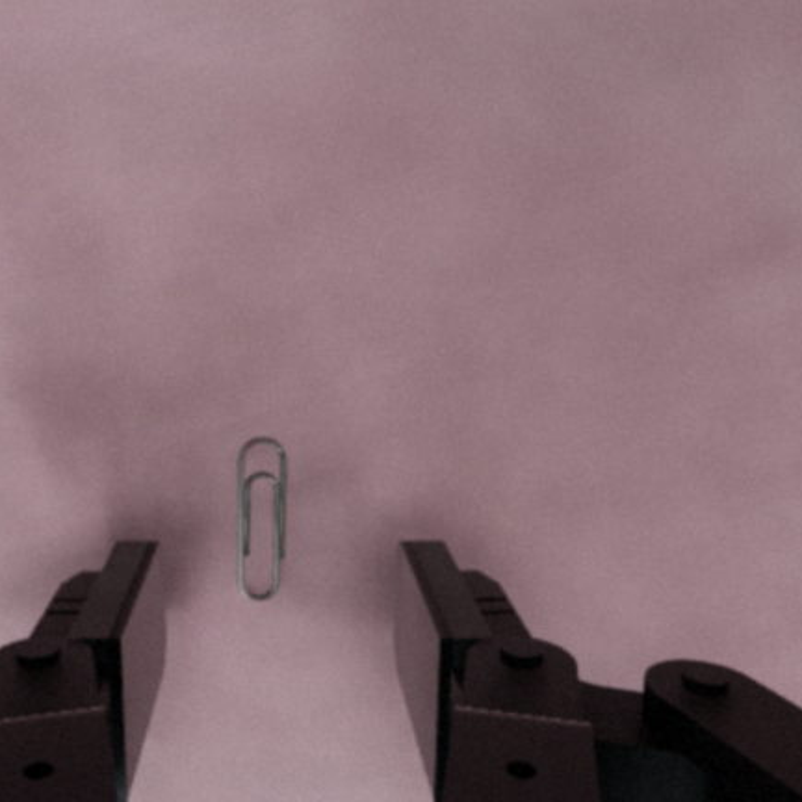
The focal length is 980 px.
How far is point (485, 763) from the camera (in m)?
0.08
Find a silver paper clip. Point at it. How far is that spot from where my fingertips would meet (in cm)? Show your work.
Where the fingertips would meet: at (280, 613), depth: about 15.0 cm
Silver paper clip: at (279, 494), depth: about 15.9 cm
Ahead = object depth - fingertip depth = 15.9 - 15.0 = 0.9 cm
Right of the fingertips: about 0.0 cm
Down from the fingertips: about -1.7 cm
Straight-line distance = sqrt(ahead^2 + right^2 + down^2) = sqrt(0.9^2 + 0.0^2 + (-1.7)^2) = 1.9 cm
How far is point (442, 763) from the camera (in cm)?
12.0
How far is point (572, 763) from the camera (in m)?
0.08
